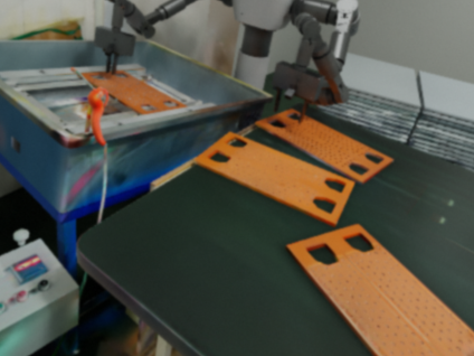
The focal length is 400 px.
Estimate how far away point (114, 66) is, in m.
1.699
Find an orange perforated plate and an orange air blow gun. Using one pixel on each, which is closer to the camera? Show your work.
Orange perforated plate: at (329, 142), depth ≈ 144.4 cm
Orange air blow gun: at (98, 106), depth ≈ 103.0 cm
Compare the depths: 103.0 < 144.4
Answer: orange air blow gun
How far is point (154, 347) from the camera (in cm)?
149.3
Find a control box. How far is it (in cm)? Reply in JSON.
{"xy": [20, 294], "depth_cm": 94.6}
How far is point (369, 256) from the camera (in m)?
0.956
